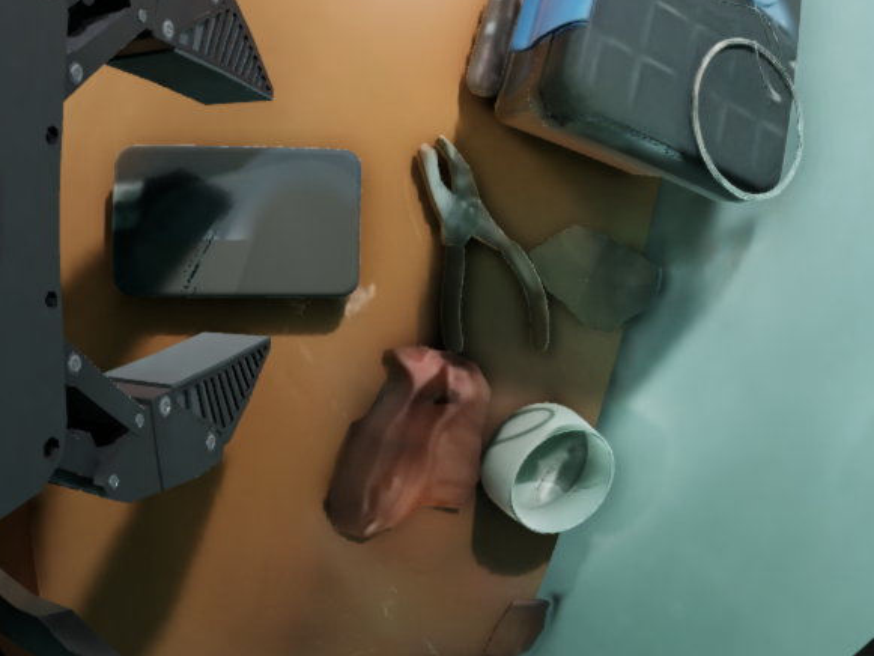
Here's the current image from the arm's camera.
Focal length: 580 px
* **the dark grey rectangular block compared to the small white cup, nearer:** The dark grey rectangular block
* **the flat grey-green scrap at [576, 255] width, estimated:** 4.3cm
* **the reddish-brown cloth at [427, 397] range from camera:** 25.6cm
